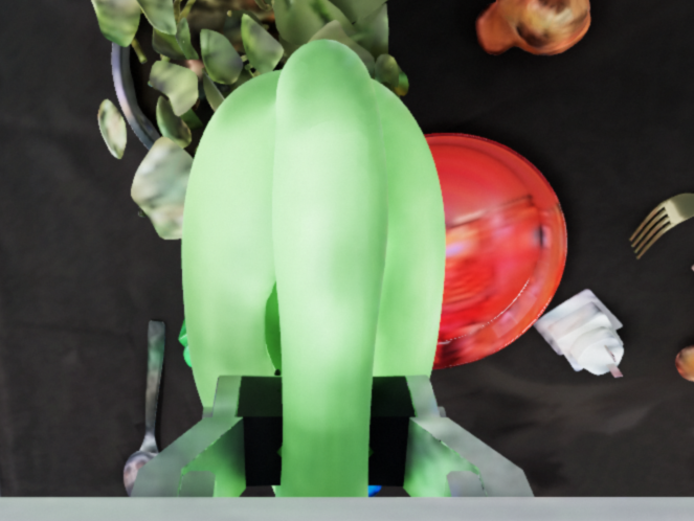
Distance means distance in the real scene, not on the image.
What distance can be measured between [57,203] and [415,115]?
11.08 inches

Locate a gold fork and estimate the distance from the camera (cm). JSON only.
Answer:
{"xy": [691, 206], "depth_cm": 56.6}

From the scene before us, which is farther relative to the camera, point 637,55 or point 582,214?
point 582,214

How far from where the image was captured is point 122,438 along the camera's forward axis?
2.073ft

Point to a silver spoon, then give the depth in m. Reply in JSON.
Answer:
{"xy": [155, 342], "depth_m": 0.589}

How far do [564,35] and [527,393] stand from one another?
1.020 feet

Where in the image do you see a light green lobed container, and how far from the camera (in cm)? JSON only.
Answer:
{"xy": [309, 168], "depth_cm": 11.7}

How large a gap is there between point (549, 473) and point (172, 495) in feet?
2.030

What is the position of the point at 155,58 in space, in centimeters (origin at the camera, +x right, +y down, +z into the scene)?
(-10.7, -11.3, 39.1)

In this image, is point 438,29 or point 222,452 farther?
point 438,29

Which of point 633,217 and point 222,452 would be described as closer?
point 222,452

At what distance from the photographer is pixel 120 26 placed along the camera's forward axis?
328 mm

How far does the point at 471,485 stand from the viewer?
122 mm

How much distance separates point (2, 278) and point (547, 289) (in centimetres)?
43.8

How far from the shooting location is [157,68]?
0.325 meters

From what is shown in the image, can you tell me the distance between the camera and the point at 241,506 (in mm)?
105

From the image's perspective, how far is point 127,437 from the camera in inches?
24.86

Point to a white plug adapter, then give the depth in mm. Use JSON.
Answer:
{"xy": [565, 331], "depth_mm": 587}

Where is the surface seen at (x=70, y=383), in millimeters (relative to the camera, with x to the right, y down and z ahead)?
(-242, 108, 604)

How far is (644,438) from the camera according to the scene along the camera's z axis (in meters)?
0.663

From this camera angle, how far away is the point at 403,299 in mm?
168
